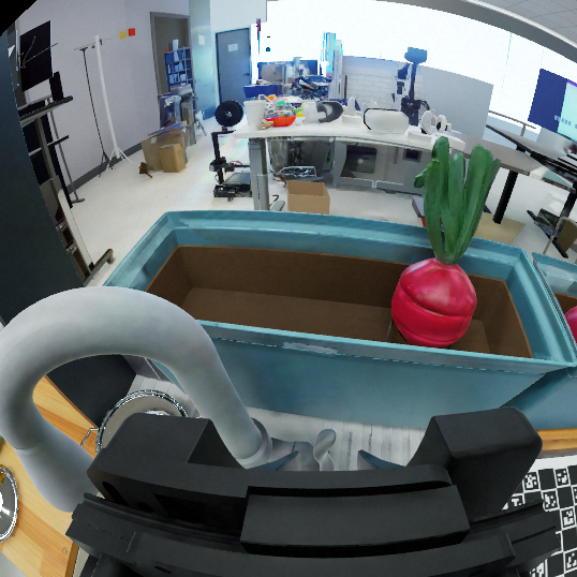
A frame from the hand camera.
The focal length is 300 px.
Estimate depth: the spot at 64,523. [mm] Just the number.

164

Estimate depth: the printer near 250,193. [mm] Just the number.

1972

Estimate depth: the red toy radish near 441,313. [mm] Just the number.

136

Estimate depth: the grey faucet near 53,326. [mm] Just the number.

61

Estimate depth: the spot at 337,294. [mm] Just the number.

210

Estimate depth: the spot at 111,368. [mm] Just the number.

255

